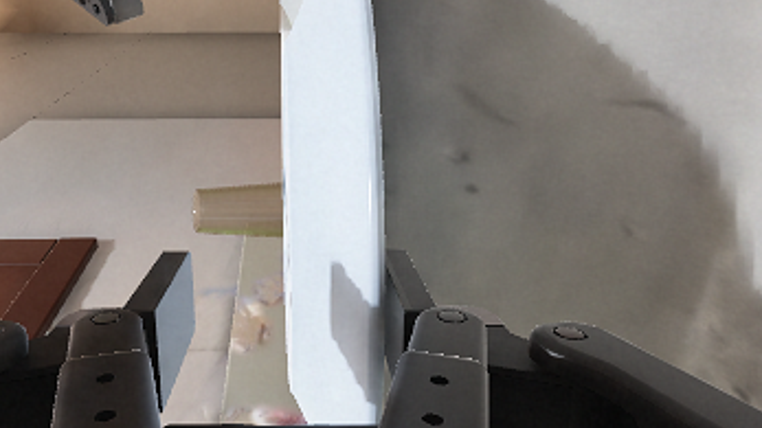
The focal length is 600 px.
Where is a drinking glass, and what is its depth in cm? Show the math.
Pixel: (242, 218)
Edges: (238, 187), (238, 234)
Span in pixels = 234 - 187 = 47 px
Actual span: about 5.3 cm
Distance from the camera = focal length * actual span / span in pixels = 600 * 5.3 / 47 = 67.7 cm
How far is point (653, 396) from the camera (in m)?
0.079
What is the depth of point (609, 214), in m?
0.168
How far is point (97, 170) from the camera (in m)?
0.987
